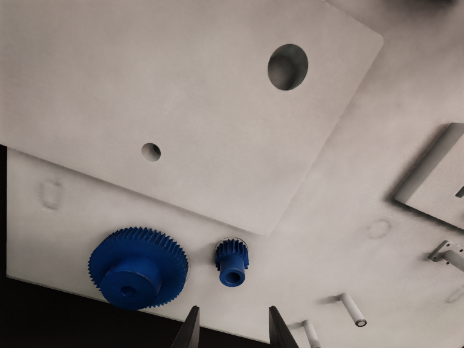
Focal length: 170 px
How long is a straight line from the fingertips to the blue gear at 229,252 (meters)? Roughly is fine. Return JSON.
Answer:
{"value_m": 0.04}
How long is a straight line from the fingertips to the surface at 454,325 (meters)? Roughly is fine. Return JSON.
Answer:
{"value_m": 0.22}
How long is a straight line from the fingertips to the large blue gear at 162,265 (meters)? Roughly is fine. Return JSON.
Answer:
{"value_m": 0.06}
How long is a straight line from the fingertips to the surface at 91,294 (meters)? Roughly is fine. Return JSON.
Answer:
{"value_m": 0.13}
